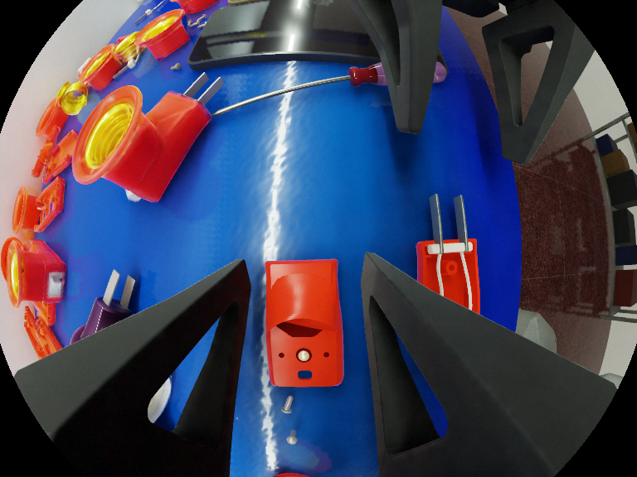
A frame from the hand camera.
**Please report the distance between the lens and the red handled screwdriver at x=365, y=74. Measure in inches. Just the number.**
3.6

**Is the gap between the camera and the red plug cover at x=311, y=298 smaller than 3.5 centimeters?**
No.

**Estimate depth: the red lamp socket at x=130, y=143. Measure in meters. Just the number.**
0.059

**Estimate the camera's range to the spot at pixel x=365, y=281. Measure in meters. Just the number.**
0.075

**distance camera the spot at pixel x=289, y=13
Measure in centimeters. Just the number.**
10.2

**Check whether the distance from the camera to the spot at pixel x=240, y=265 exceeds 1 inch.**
Yes.

